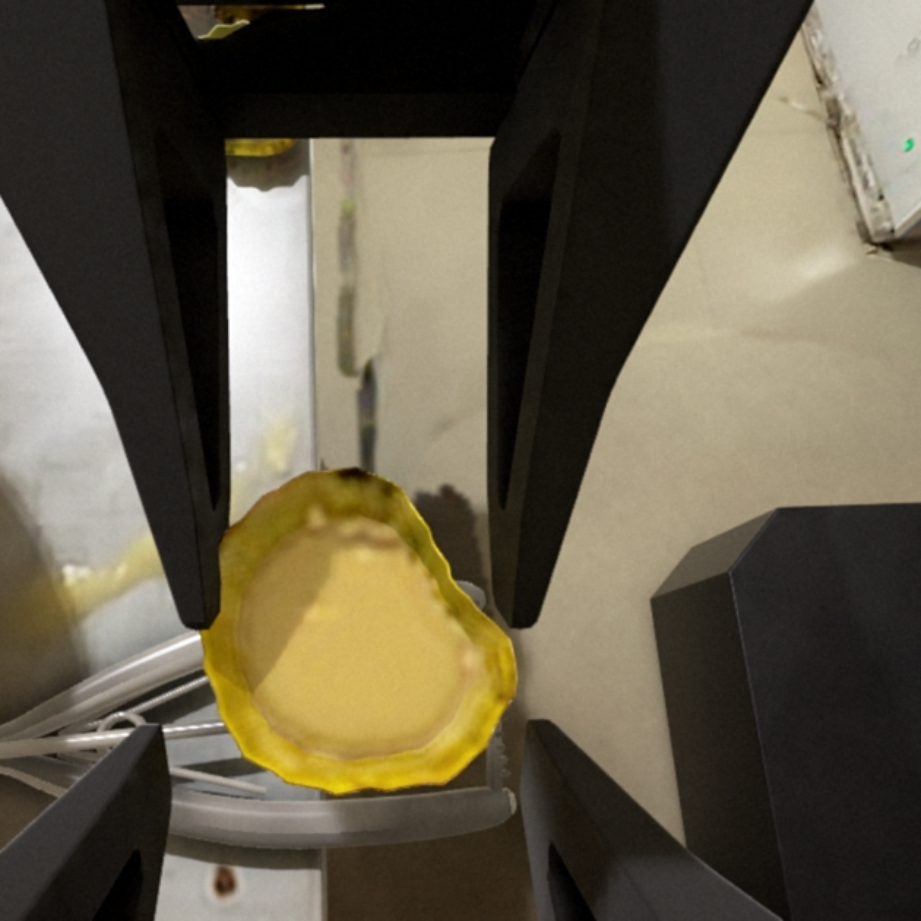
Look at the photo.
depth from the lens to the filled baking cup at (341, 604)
113 mm.

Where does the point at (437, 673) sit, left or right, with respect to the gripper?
Right.

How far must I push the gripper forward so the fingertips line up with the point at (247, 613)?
14 mm.

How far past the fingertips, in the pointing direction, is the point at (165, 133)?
18 mm.

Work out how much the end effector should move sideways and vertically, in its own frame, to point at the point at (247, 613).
14 mm left, 14 mm up.

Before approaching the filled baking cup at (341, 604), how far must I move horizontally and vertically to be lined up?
1 mm left, 14 mm up.

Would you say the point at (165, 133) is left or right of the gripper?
Left.

